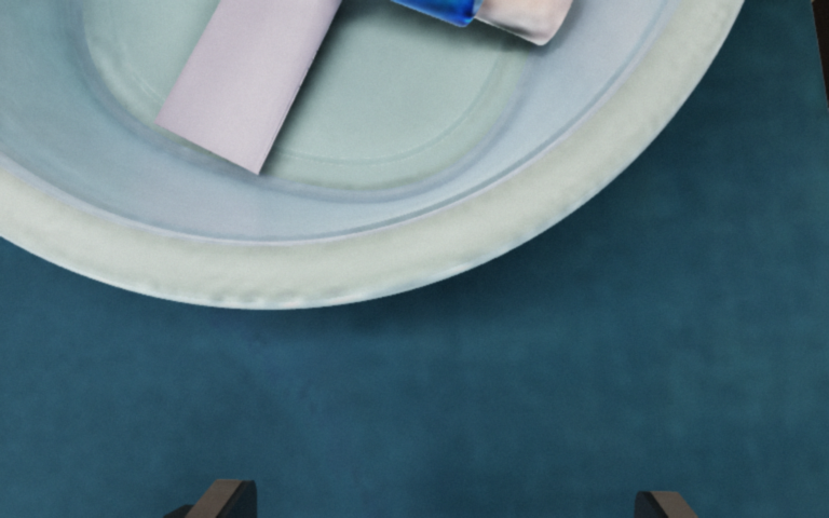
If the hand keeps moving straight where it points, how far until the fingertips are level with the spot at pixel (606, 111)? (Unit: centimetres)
about 5 cm
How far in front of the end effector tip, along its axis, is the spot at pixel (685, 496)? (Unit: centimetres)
about 12 cm
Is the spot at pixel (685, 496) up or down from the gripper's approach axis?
down
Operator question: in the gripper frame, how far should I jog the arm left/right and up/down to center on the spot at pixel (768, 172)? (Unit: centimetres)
12 cm to the right / 7 cm up
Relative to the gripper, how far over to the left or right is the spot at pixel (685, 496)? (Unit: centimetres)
8 cm to the right
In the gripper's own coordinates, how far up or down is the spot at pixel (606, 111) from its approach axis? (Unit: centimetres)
8 cm up
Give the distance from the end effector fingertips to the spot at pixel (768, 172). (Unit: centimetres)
about 20 cm
